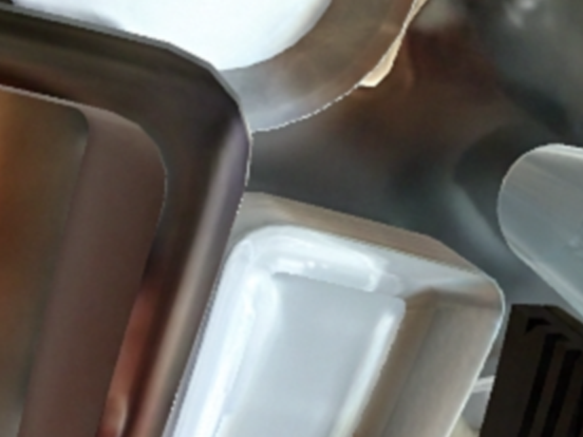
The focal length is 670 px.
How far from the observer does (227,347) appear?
262 mm

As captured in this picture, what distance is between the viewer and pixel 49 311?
28.3cm

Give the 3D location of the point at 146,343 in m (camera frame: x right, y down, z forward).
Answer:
(-0.038, 0.033, 0.171)

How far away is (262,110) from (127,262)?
80 mm

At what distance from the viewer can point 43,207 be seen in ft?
0.926

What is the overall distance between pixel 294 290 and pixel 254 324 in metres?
0.021

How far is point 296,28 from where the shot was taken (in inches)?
10.16

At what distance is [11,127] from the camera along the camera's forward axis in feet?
0.888

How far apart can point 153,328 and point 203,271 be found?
20mm

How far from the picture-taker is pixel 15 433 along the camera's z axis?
1.007 feet

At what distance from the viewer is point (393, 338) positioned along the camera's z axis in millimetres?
284

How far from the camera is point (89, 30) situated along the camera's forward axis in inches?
5.88

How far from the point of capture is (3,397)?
301 mm

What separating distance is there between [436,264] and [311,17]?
10.5 centimetres

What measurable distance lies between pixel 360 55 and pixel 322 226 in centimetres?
6.4

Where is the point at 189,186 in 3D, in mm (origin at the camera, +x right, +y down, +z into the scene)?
(-25, -8, 164)

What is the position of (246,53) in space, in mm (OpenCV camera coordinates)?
(-16, -64, 256)

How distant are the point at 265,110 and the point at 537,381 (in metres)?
0.183
